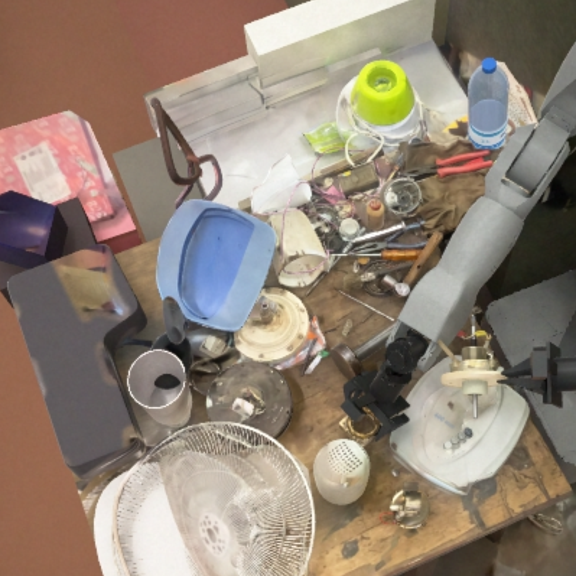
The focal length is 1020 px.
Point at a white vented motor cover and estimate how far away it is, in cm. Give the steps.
Location: (345, 474)
Edge pixels: (313, 472), (369, 472)
Apparent size = 369 - 313 = 56 px
Physical size: about 10.8 cm
Distance = focal length * physical size / apparent size = 1020 * 10.8 / 56 = 196.7 cm
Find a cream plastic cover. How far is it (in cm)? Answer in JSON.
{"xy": [299, 249], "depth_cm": 212.9}
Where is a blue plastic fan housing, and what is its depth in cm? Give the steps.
Location: (211, 285)
Edge pixels: (192, 321), (230, 207)
Apparent size = sqrt((230 - 192)^2 + (321 - 207)^2) = 120 px
Physical size: about 26.1 cm
Distance = focal length * physical size / apparent size = 1020 * 26.1 / 120 = 221.8 cm
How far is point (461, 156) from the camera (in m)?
2.279
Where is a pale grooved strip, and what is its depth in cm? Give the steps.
Location: (207, 83)
Edge pixels: (148, 116), (255, 63)
Apparent size = sqrt((255 - 148)^2 + (116 - 63)^2) = 119 px
Physical size: about 28.2 cm
Distance = focal length * physical size / apparent size = 1020 * 28.2 / 119 = 241.7 cm
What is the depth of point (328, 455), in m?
1.928
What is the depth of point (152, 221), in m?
3.355
